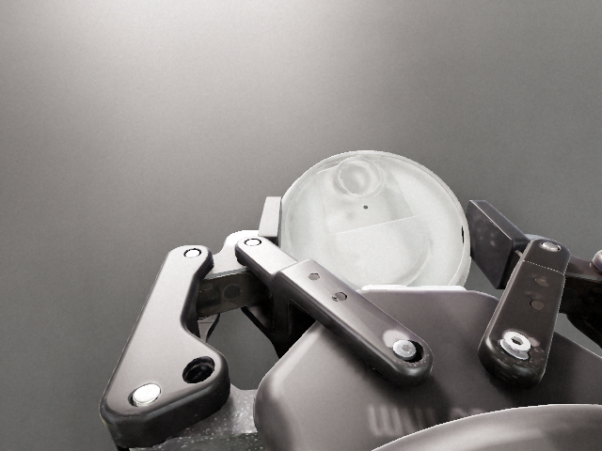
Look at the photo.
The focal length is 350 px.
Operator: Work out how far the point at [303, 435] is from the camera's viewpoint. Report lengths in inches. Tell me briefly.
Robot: Roughly 2.5 inches from the viewpoint.
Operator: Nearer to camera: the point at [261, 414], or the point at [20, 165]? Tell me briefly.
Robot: Going with the point at [261, 414].
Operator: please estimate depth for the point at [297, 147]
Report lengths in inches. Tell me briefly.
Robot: About 9.4 inches.
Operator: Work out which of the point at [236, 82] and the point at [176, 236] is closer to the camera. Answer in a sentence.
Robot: The point at [176, 236] is closer to the camera.
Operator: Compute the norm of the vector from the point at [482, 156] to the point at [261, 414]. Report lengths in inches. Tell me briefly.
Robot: roughly 8.8 inches
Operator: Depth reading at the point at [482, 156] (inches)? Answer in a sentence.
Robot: I'd estimate 9.2 inches.
